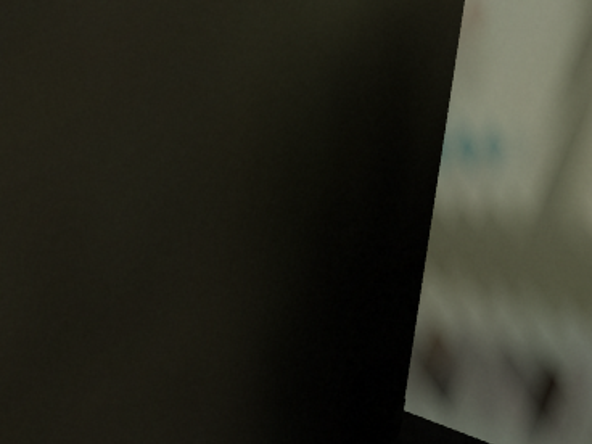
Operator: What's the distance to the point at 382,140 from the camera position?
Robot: The point at 382,140 sits about 61.4 inches away.
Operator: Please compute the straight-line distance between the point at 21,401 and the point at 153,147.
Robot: It's about 13.3 inches.
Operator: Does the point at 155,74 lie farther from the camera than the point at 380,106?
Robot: no
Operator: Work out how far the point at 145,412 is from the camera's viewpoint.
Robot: 40.5 inches or so.
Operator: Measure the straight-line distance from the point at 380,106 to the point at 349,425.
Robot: Looks like 29.7 inches.
